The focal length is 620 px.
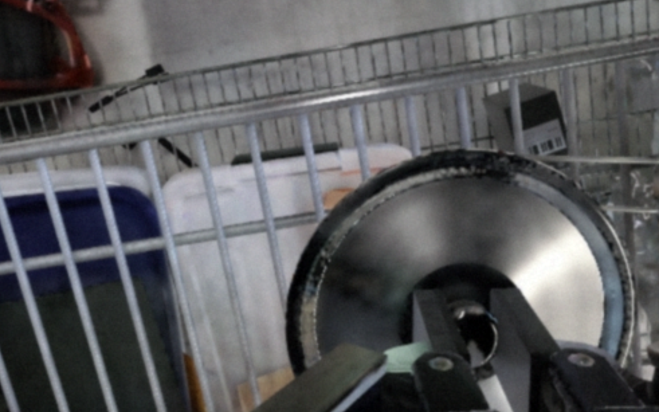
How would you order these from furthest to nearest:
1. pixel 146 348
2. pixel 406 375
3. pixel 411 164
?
pixel 146 348
pixel 411 164
pixel 406 375

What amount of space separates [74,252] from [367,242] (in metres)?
0.139

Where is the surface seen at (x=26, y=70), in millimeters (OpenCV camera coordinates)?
(-418, -188, 864)

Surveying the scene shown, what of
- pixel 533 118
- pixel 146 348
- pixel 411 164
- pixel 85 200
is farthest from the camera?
pixel 533 118

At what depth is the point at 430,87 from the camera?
0.730ft

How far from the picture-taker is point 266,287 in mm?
702

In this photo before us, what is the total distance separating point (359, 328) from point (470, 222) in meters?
0.042

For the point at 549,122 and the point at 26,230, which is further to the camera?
the point at 549,122

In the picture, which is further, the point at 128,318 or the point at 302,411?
the point at 128,318

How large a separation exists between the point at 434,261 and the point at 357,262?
21mm

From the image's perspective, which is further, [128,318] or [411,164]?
[128,318]

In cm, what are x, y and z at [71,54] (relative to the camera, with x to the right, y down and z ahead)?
(-36.7, -21.7, 88.9)

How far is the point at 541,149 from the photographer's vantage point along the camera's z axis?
705 millimetres

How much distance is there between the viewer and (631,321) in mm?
169

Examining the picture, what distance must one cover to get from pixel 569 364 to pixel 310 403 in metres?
0.053

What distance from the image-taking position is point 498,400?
17.6 centimetres

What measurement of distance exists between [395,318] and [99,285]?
557mm

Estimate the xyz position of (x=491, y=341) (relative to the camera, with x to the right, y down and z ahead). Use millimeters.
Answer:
(42, 35, 160)

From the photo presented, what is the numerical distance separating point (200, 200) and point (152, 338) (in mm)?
156

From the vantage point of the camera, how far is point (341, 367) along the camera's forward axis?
0.379 ft

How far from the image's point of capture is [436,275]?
16.6 centimetres

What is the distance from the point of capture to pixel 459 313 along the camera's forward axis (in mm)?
159

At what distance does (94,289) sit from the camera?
0.660m
